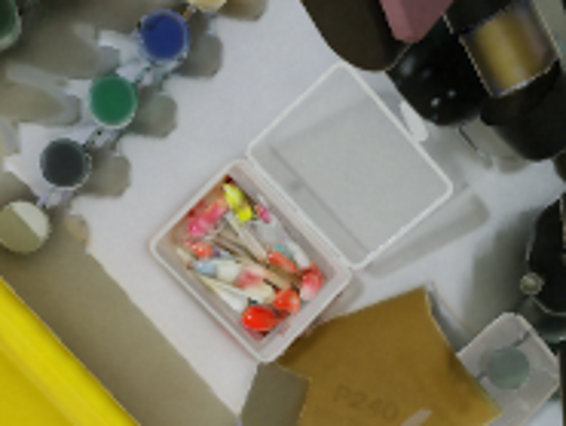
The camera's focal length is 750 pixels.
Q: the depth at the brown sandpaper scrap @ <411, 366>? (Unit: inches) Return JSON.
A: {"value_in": 12.4}
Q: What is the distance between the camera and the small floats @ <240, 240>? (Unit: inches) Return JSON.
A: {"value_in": 11.9}
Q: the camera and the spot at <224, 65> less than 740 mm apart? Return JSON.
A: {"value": true}
